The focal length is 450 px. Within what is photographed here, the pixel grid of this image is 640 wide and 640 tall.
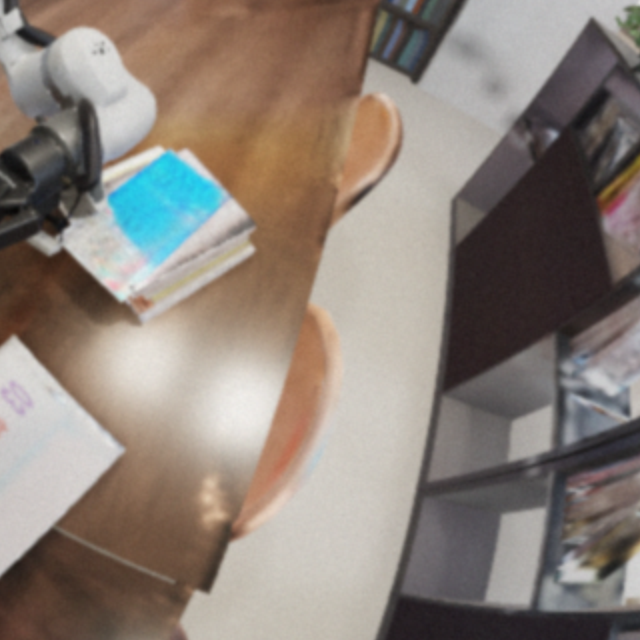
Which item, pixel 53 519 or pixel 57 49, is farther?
pixel 53 519

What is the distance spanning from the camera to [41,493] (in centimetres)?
49.6

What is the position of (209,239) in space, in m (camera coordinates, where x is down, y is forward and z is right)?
(-0.126, 0.688, -0.174)

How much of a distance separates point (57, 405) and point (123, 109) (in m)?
0.41

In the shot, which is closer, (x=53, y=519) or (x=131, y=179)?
(x=53, y=519)

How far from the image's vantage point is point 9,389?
0.53 m

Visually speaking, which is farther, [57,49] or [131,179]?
[131,179]

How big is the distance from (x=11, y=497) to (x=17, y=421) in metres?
0.11

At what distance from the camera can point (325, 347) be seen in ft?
2.49

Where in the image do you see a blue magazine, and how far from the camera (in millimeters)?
(151, 221), 657 millimeters

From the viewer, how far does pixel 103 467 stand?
545mm

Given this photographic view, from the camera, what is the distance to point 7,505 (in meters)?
0.47

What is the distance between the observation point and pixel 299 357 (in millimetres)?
852

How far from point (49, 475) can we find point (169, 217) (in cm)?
43.3

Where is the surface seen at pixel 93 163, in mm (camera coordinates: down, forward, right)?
(-164, 418, -241)

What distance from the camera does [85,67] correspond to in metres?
0.41

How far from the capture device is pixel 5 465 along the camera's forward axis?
48.7cm

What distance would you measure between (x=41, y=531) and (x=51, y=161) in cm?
47.2
